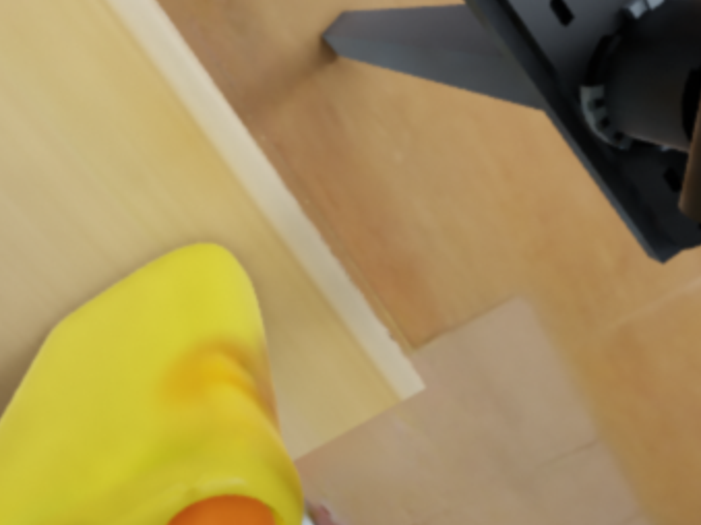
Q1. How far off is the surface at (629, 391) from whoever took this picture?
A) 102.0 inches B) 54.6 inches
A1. B

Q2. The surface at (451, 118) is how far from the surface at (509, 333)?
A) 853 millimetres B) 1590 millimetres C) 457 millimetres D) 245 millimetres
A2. C

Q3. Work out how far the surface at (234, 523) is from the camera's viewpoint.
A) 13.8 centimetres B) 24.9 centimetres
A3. A

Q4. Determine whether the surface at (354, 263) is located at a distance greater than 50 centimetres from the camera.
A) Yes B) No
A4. A

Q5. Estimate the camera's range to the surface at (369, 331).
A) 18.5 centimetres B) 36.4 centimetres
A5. B

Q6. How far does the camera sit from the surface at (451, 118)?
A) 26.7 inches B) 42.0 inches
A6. B

